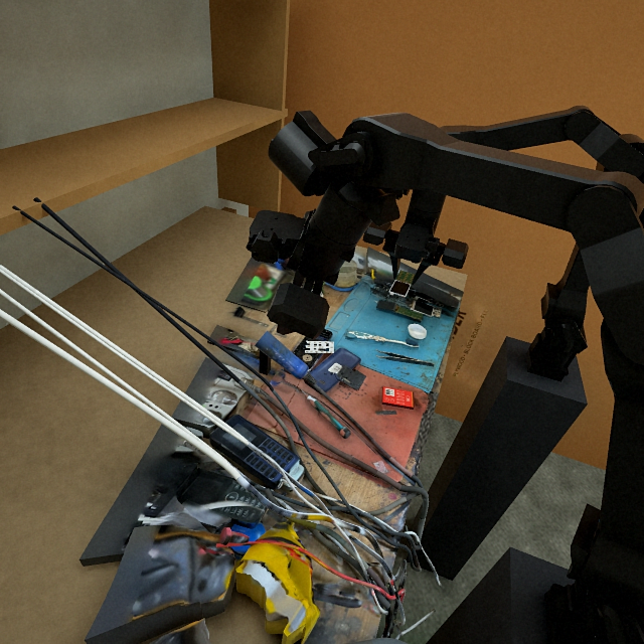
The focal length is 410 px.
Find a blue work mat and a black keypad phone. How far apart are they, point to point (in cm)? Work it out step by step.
Blue work mat: at (362, 310), depth: about 87.3 cm
Black keypad phone: at (221, 496), depth: about 50.9 cm
Difference across the image: about 32.2 cm
Depth difference = 87.3 - 50.9 = 36.4 cm
Distance = sqrt(difference across the image^2 + depth difference^2) = sqrt(32.2^2 + 36.4^2) = 48.6 cm
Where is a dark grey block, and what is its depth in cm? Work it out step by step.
Pixel: (179, 593)
Edge pixels: (116, 573), (213, 615)
Size in the image = sqrt((213 - 116)^2 + (615 - 573)^2) = 106 px
Actual size: about 10.8 cm
Distance = focal length * actual size / size in the image = 410 * 10.8 / 106 = 41.8 cm
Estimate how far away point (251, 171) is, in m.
1.18
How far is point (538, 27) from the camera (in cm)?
95.1
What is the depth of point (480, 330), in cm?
144.2
